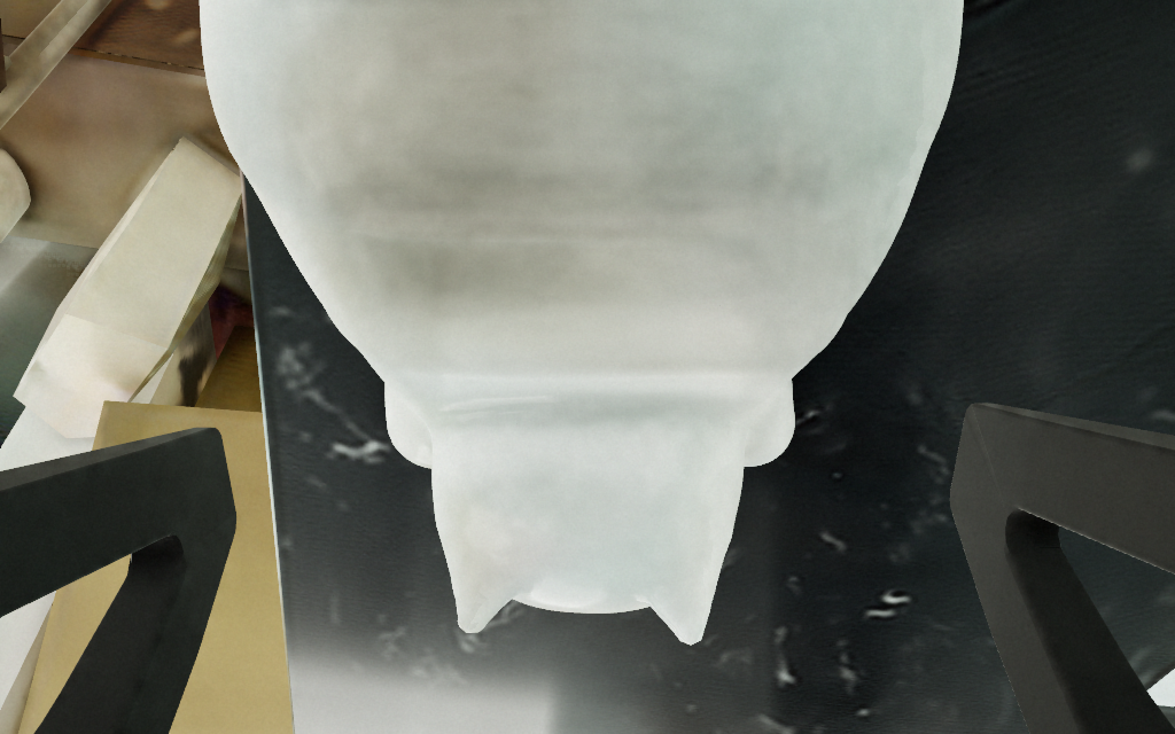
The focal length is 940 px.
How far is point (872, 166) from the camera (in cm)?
9.5
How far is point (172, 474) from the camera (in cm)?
9.9
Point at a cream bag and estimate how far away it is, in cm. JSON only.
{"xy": [140, 333], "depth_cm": 68.1}
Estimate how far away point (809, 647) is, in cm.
30.2
